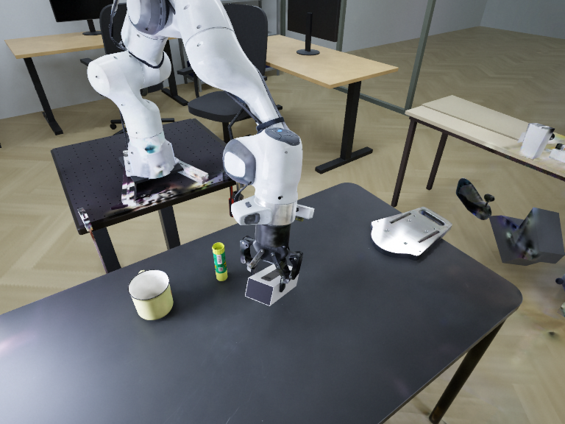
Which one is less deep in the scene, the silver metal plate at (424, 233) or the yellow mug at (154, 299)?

the yellow mug

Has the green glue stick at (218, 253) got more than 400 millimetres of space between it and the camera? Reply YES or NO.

YES

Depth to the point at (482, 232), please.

2311 millimetres

